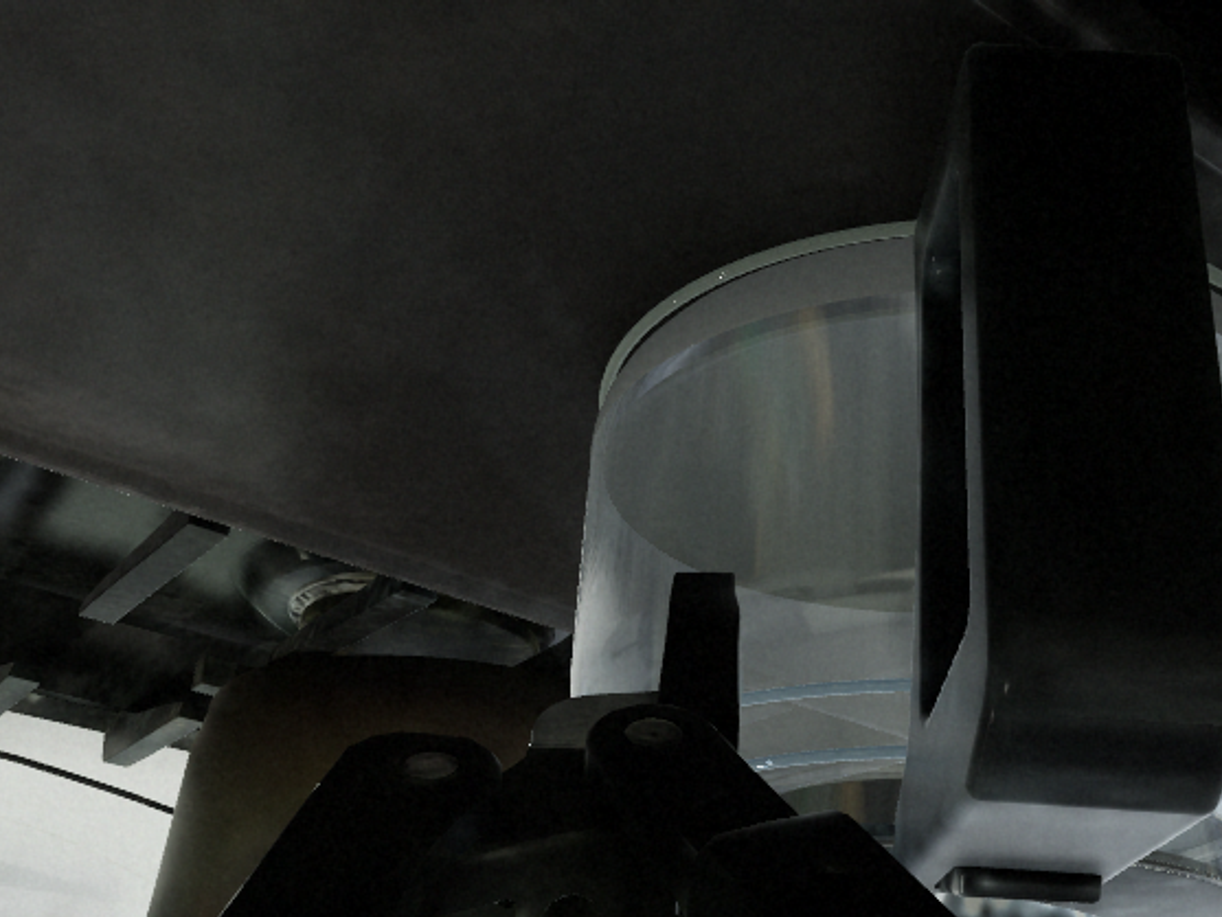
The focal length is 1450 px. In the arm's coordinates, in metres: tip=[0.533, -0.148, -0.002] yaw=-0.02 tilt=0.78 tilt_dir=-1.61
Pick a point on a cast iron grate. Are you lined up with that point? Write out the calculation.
Cast iron grate: at (176, 718)
Where the gripper would land, going straight down: (968, 253)
Gap right in the picture ≈ -0.210 m
Gap up in the picture ≈ -0.310 m
Picture right, in the arm's axes = (cos(yaw), sin(yaw)) = (cos(-0.02), sin(-0.02)) = (1.000, -0.020)
Picture up, in the arm's axes = (-sin(yaw), cos(yaw)) = (0.020, 1.000)
Move = gap right × picture right + gap up × picture up = -0.210 × (1.000, -0.020) + (-0.310) × (0.020, 1.000) = (-0.216, -0.306) m
New position = tip + move = (0.533, -0.148) + (-0.216, -0.306) = (0.317, -0.454) m
Distance to move = √((-0.216)² + (-0.306)²) = 0.375 m
Lined up (within 0.02 m)? 0.375 ≥ 0.02, so no
